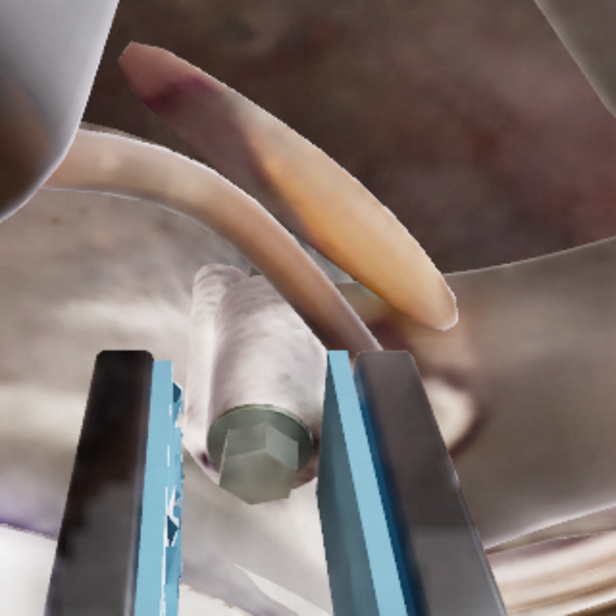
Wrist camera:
Is the gripper lined up with the point at 104,58 to within 1 cm?
[1] No
[2] Yes
Answer:
[1]
Quick check: fingertips to the point at 453,228, along the approach axis, how far?
[1] 1.5 cm
[2] 4.7 cm
[3] 2.7 cm
[4] 8.3 cm
Answer:
[4]
How far to go forward till I'm level with the point at 459,22?
[1] 3.9 cm
[2] 8.0 cm
[3] 1.9 cm
[4] 0.9 cm
Answer:
[2]
For this frame, decide whether the end effector is aligned with the point at 459,22 to within 3 cm.
[1] No
[2] Yes
Answer:
[1]
Please check if the fingers are aligned to the point at 453,228 within 2 cm.
[1] Yes
[2] No
Answer:
[2]
Looking down the gripper's axis, how far ahead of the tips is the point at 104,58?
[1] 23.4 cm
[2] 8.5 cm
[3] 14.1 cm
[4] 5.2 cm
Answer:
[2]
